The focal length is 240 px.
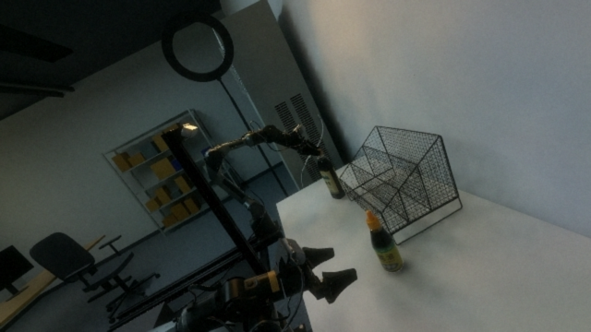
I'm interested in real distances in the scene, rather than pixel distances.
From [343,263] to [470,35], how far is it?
644mm

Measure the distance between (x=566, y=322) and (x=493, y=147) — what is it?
0.354 m

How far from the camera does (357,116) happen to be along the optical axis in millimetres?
1234

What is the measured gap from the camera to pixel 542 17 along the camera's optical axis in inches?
14.85

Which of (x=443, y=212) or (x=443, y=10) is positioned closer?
(x=443, y=10)

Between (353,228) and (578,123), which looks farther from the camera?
(353,228)

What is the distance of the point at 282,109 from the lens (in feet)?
4.809

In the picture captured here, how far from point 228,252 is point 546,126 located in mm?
1138

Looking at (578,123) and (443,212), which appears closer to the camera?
(578,123)

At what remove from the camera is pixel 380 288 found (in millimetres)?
603

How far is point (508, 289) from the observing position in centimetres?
47.1

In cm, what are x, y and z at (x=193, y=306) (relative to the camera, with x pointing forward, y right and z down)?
(45.7, -19.1, 26.4)

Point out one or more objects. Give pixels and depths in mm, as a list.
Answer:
- dark vinegar bottle (332, 183): 1065 mm
- seasoning bottle (382, 247): 597 mm

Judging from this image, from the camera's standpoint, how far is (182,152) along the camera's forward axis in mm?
691

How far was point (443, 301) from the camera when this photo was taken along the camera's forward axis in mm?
507

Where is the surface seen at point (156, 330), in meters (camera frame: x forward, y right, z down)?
(0.455, -0.259, 0.307)

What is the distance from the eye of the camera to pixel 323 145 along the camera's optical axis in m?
1.548

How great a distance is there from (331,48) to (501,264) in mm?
994
